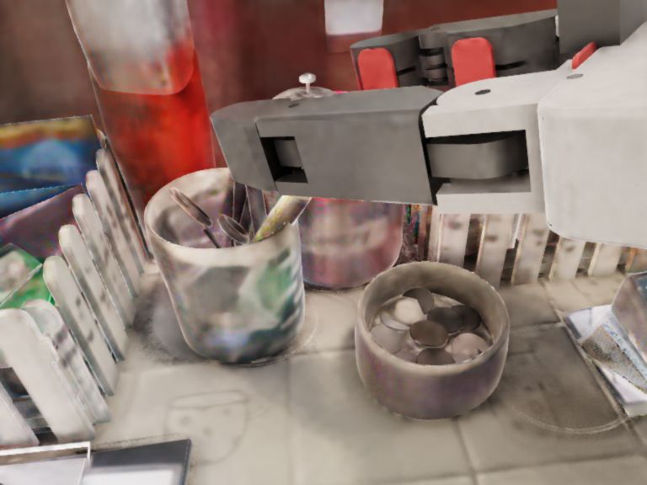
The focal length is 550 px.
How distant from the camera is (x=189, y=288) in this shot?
33.1 cm

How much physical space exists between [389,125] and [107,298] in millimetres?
237

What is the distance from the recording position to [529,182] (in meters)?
0.204

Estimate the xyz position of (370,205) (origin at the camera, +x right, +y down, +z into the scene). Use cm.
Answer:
(3.2, -2.6, 37.7)

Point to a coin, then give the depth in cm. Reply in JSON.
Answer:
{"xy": [470, 318], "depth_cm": 36.2}

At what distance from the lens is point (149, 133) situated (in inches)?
14.89

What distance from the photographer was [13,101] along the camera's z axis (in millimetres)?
437

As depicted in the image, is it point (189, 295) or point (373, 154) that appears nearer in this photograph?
point (373, 154)

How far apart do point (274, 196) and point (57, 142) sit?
17.0 cm

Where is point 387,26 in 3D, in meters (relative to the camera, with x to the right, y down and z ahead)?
(0.050, -0.169, 0.432)

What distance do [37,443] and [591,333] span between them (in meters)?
0.360

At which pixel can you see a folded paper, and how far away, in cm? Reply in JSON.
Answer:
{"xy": [622, 361], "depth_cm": 35.3}

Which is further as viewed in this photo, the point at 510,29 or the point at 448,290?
the point at 448,290

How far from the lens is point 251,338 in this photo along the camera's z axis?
1.177 feet

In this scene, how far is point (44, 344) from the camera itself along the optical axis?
27.9 cm

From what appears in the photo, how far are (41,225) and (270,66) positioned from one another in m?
0.209

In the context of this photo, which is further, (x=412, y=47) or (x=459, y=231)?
(x=459, y=231)

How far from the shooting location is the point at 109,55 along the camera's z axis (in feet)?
1.133

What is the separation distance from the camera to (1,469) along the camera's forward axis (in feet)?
1.005
